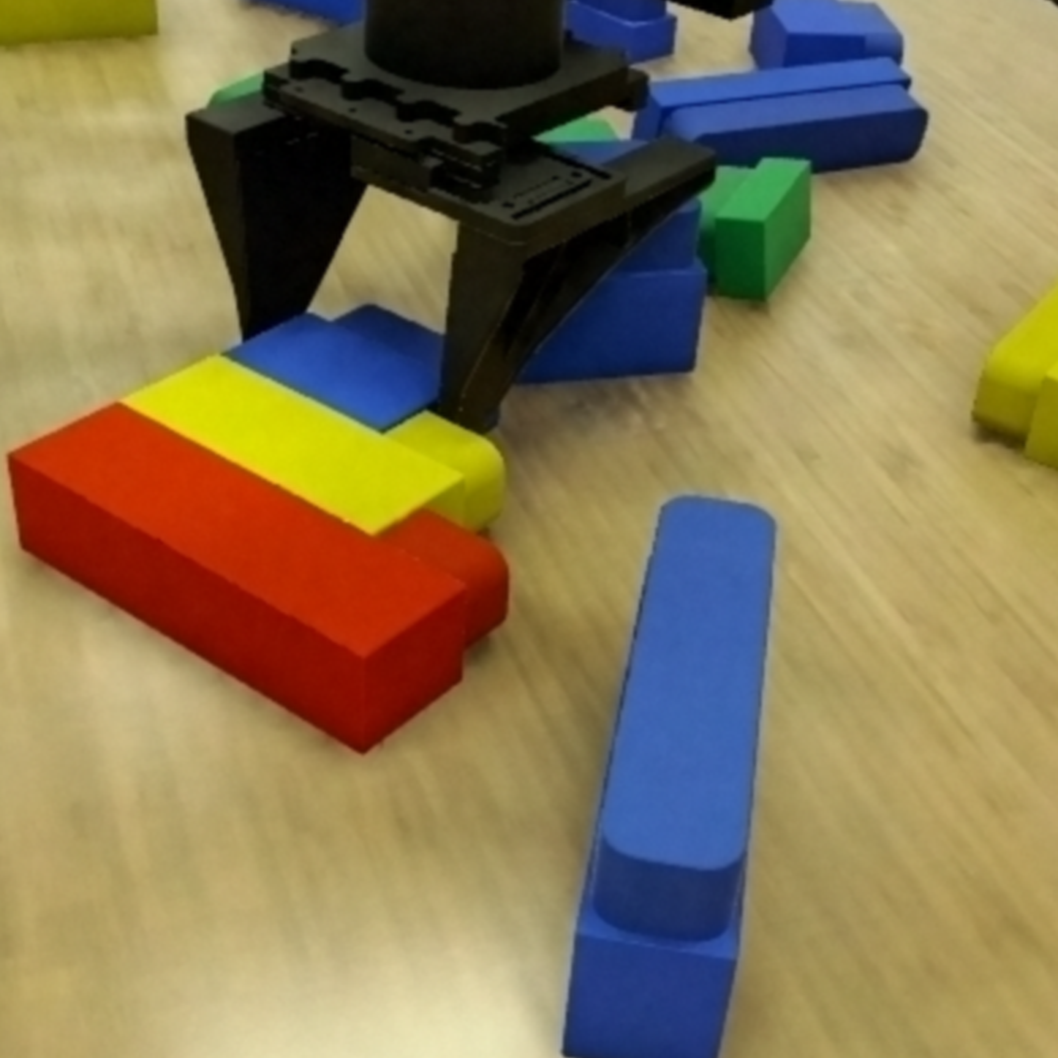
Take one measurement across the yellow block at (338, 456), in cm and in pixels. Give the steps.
Actual size ~ 10.9 cm
Endpoints: (125, 398), (502, 501)
Apparent size = sqrt((502 - 125)**2 + (501 - 398)**2) = 391 px
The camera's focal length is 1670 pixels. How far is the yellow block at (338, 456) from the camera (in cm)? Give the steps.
Depth = focal length * actual size / apparent size = 1670 * 10.9 / 391 = 46.6 cm
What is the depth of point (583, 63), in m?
0.483
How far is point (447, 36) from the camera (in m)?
0.449
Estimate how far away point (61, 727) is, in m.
0.406
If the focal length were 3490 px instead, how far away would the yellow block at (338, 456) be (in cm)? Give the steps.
Depth = focal length * actual size / apparent size = 3490 * 10.9 / 391 = 97.3 cm
